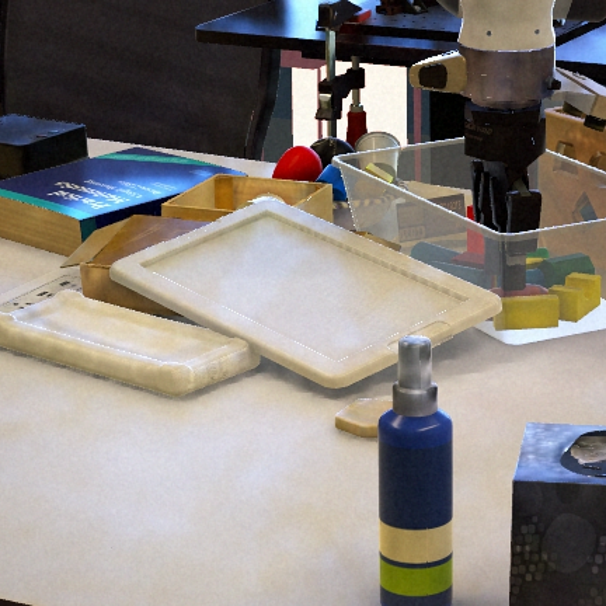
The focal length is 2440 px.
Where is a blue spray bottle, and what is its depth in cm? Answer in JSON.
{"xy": [429, 577], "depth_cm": 163.8}
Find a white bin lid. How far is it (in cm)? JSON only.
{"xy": [334, 334], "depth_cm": 214.1}
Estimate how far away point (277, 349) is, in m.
2.11
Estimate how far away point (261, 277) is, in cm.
225.6
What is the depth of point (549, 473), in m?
1.54
